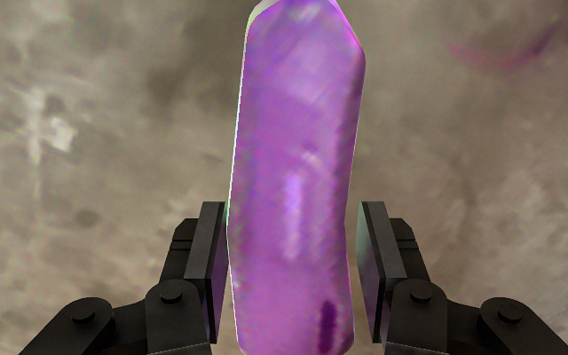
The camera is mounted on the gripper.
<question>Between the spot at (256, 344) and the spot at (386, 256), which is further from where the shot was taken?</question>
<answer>The spot at (256, 344)</answer>
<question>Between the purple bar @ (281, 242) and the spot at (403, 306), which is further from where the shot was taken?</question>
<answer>The purple bar @ (281, 242)</answer>
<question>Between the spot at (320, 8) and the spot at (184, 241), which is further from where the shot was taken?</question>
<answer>The spot at (184, 241)</answer>
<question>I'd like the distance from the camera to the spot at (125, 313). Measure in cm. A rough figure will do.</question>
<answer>12 cm</answer>
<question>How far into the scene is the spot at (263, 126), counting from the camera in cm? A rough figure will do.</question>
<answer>14 cm</answer>
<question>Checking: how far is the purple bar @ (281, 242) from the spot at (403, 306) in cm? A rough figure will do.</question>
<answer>5 cm</answer>
